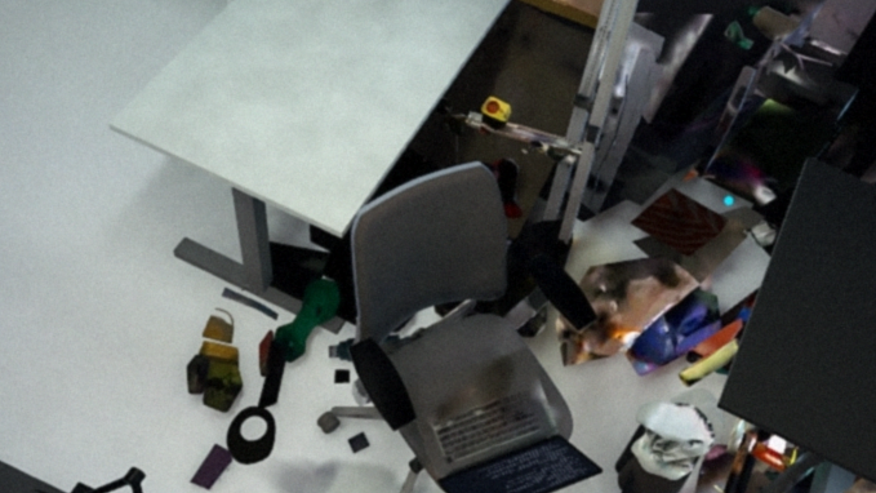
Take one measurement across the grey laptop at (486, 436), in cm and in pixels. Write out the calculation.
True span ≈ 34.5 cm
Edge pixels: (429, 460), (550, 411)
Span in pixels = √((550 − 429)² + (460 − 411)²) = 131 px
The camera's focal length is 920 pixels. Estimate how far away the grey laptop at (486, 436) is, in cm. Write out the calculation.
Depth = focal length × true span ÷ span in pixels = 920 × 34.5 ÷ 131 = 242.3 cm
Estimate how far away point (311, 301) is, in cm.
312.6
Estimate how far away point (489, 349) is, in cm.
262.5
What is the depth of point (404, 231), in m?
2.273
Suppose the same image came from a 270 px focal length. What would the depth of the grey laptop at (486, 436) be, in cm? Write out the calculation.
Depth = focal length × true span ÷ span in pixels = 270 × 34.5 ÷ 131 = 71.1 cm
